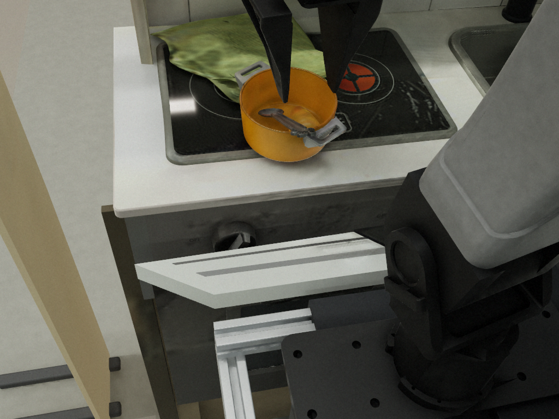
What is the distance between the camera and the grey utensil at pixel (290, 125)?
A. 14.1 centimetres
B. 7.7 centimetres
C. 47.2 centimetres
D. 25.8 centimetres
C
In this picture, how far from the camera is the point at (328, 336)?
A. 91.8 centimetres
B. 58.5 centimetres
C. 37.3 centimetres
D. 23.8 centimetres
C
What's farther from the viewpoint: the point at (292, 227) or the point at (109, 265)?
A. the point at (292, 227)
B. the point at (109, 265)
B
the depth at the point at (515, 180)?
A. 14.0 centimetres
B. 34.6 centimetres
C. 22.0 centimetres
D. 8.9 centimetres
C
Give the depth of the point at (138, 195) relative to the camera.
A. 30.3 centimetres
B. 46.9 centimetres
B
